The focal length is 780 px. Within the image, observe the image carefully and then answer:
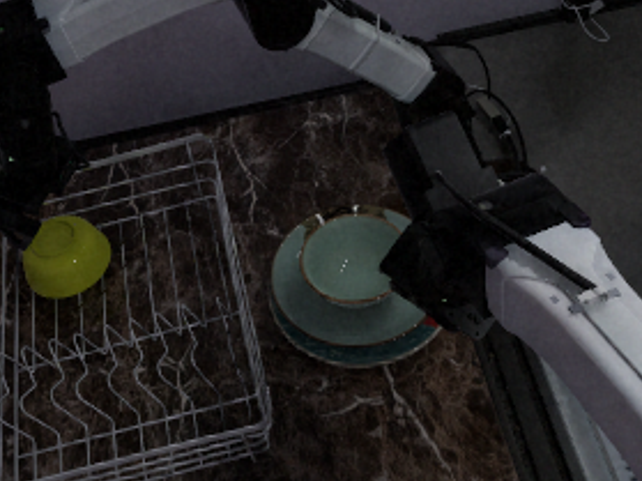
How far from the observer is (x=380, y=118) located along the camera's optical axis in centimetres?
110.6

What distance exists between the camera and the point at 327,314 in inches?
35.34

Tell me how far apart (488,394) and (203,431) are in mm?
309

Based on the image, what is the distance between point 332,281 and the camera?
0.906 metres

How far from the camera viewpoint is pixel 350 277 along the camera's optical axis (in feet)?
2.994

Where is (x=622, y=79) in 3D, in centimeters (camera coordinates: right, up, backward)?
(40.6, 21.8, -109.6)

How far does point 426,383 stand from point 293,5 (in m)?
0.418

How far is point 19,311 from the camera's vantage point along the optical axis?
3.169 ft

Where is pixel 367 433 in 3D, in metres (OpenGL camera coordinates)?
(0.048, -0.204, -0.824)

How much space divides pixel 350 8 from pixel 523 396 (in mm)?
442

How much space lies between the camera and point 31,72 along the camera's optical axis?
67.5 cm

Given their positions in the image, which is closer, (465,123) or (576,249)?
(576,249)

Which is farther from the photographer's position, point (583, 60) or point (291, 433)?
point (583, 60)

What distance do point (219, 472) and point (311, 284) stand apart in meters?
0.223

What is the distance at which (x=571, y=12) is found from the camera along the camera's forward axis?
1.161 meters

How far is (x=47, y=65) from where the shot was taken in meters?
0.692

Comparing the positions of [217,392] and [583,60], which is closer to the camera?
[217,392]
